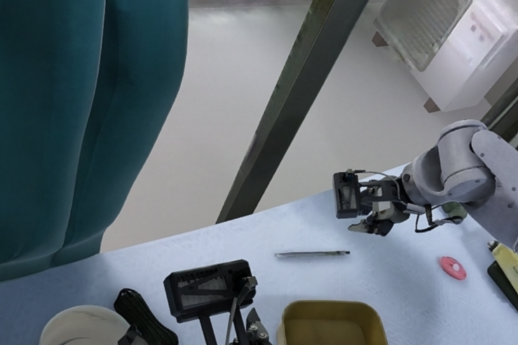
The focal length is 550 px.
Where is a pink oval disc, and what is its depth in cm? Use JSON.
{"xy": [457, 269], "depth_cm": 106.9}
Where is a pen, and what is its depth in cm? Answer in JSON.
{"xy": [309, 255], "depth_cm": 95.7}
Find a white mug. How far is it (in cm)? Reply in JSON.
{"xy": [95, 330], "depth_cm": 73.9}
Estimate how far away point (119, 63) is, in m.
0.428
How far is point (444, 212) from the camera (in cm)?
115.8
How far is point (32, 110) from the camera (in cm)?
43.2
